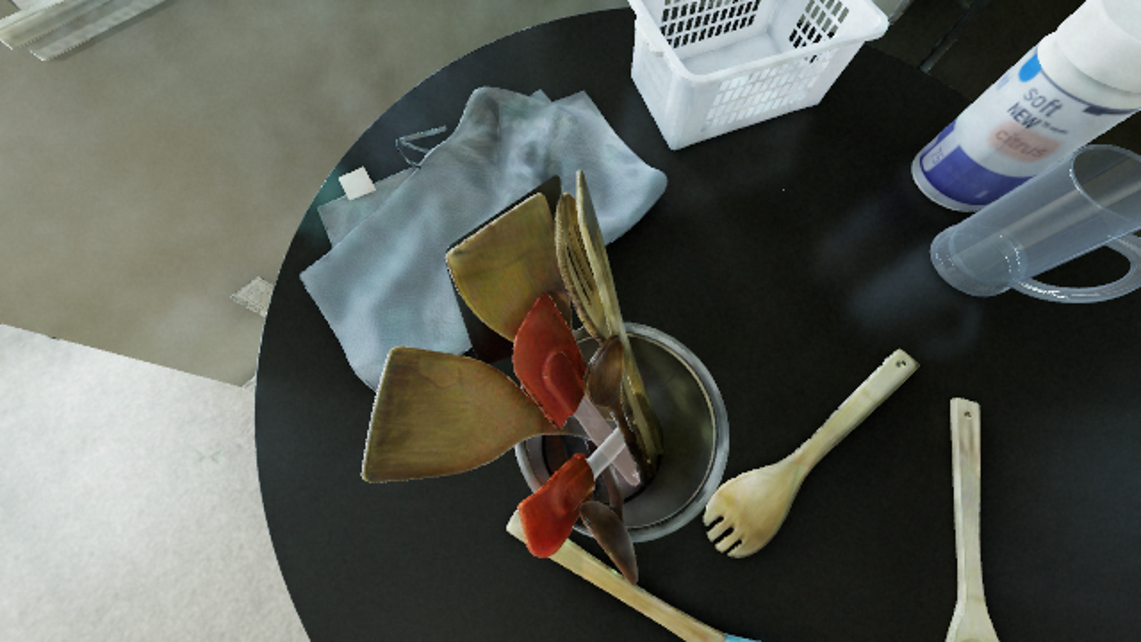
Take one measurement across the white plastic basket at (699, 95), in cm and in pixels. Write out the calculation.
Actual span ≈ 27.5 cm
Edges: (631, 74), (837, 74)
Apparent span = 837 - 631 = 206 px
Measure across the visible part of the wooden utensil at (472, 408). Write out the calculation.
Actual span ≈ 6.1 cm
Edges: (469, 356), (477, 467)
Apparent span = √((477 - 469)² + (467 - 356)²) = 111 px
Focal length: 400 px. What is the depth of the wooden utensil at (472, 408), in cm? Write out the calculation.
Depth = focal length × actual span / apparent span = 400 × 6.1 / 111 = 22.0 cm
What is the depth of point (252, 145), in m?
0.74
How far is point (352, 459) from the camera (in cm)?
41.3
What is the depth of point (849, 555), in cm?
38.6
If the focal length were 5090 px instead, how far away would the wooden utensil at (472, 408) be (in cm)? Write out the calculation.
Depth = focal length × actual span / apparent span = 5090 × 6.1 / 111 = 279.7 cm
